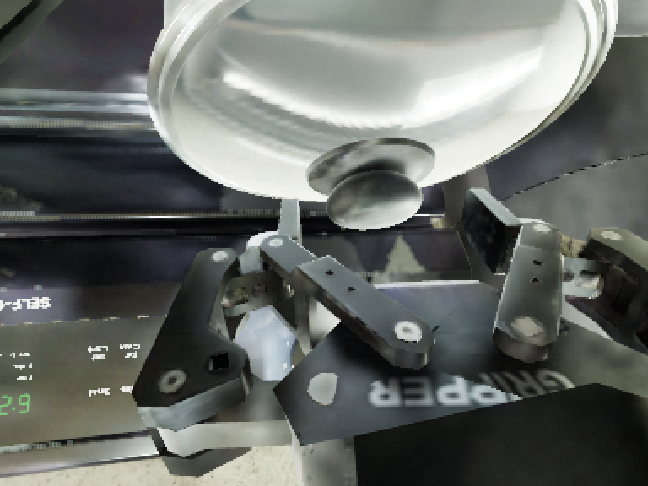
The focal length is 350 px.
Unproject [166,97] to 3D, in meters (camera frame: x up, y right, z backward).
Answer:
(0.057, -0.062, -0.135)

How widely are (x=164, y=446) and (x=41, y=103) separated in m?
0.305

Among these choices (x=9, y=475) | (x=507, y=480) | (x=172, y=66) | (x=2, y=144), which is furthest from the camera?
(x=2, y=144)

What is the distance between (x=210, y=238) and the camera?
29.6cm

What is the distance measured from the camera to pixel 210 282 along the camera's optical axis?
10.1cm

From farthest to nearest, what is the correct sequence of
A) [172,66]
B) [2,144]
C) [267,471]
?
[267,471], [2,144], [172,66]

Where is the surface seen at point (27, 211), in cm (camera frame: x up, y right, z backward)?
(2.5, -24.3, -28.0)

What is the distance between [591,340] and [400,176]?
0.091 m

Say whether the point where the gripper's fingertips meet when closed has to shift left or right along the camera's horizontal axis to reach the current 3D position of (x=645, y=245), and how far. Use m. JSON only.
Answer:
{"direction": "right", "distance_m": 0.071}

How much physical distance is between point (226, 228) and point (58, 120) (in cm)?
16.4

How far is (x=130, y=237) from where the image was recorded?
288mm

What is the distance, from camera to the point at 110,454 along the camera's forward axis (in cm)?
26.5

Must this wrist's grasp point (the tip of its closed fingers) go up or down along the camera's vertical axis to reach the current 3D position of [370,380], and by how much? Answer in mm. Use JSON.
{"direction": "down", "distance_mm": 47}

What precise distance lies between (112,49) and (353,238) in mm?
231

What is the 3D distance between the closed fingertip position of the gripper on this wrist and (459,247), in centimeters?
19.4

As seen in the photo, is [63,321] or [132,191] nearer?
[63,321]

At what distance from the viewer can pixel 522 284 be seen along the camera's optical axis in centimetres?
8.9

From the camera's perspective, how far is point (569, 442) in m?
0.041

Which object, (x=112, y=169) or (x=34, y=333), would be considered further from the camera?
(x=112, y=169)

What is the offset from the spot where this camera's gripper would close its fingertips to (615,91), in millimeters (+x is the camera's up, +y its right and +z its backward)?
(81, 165, -68)

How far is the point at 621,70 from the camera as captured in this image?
240 mm

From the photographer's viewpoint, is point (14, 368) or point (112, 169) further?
point (112, 169)

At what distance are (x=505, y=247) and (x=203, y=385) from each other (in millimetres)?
113

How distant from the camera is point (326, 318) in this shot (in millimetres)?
107

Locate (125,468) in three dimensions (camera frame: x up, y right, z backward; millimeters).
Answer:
(-235, -207, -360)

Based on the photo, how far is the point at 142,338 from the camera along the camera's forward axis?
270 mm

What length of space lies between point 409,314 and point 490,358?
19 mm
